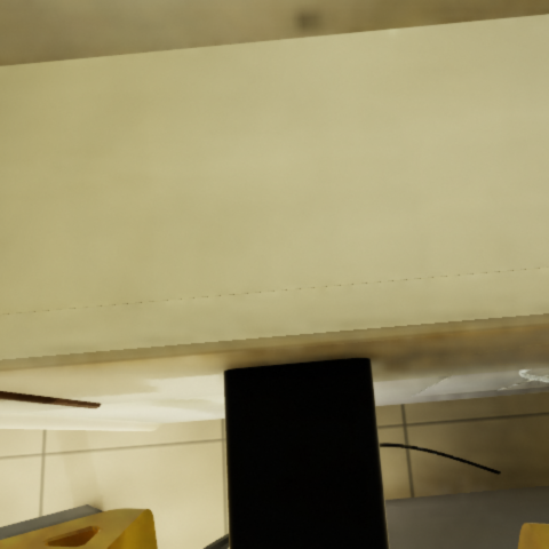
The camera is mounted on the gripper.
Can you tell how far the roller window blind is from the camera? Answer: 35.4 centimetres
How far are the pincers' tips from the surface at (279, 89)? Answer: 6.8 centimetres
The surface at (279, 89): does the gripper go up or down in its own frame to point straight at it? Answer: Up
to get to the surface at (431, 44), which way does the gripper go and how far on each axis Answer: Right 1.3 centimetres; up 7.2 centimetres; forward 2.0 centimetres
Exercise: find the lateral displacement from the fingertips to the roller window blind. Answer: Right 10.8 centimetres
